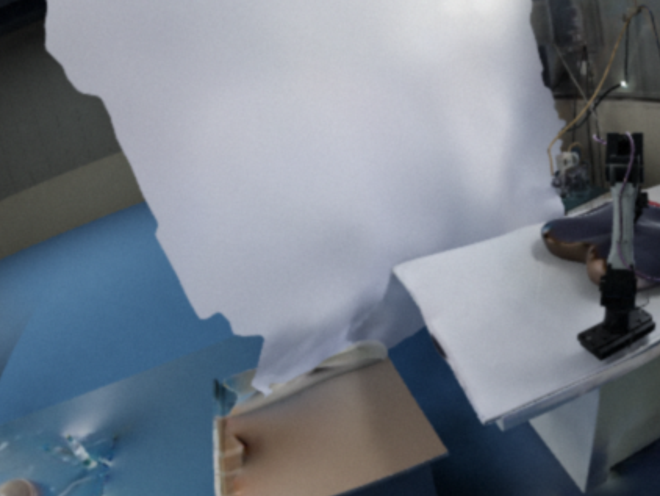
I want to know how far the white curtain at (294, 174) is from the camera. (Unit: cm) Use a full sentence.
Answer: The white curtain at (294, 174) lies at roughly 144 cm from the camera.
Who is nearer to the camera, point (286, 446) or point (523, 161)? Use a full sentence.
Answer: Of point (286, 446) and point (523, 161), the one in front from the camera's view is point (286, 446).
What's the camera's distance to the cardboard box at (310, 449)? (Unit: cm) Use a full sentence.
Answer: From the lens, the cardboard box at (310, 449) is about 115 cm away.
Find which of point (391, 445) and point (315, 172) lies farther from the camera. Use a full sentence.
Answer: Out of point (391, 445) and point (315, 172), the one further from the camera is point (315, 172).
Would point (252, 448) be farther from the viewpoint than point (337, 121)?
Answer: Nope.
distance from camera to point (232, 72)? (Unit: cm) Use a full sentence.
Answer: From the lens, point (232, 72) is about 142 cm away.
